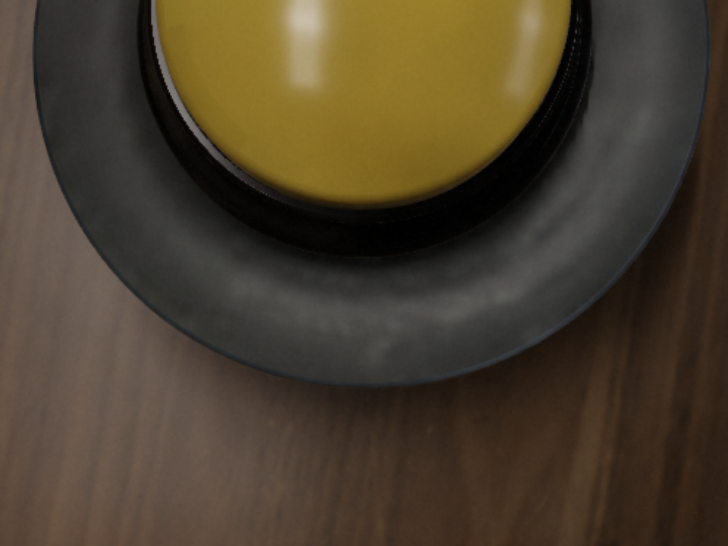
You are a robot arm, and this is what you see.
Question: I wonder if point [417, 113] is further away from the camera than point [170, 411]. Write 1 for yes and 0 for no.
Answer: 0

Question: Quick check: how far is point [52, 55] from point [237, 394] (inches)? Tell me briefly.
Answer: Measured point to point, point [52, 55] and point [237, 394] are 3.6 inches apart.

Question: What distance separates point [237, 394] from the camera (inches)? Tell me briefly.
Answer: In camera coordinates, point [237, 394] has a depth of 10.1 inches.

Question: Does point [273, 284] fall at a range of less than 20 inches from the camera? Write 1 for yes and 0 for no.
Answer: 1

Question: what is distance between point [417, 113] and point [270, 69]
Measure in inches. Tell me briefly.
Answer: Straight-line distance, point [417, 113] to point [270, 69]: 1.0 inches.

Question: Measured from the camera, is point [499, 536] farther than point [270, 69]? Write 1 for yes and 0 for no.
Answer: 1

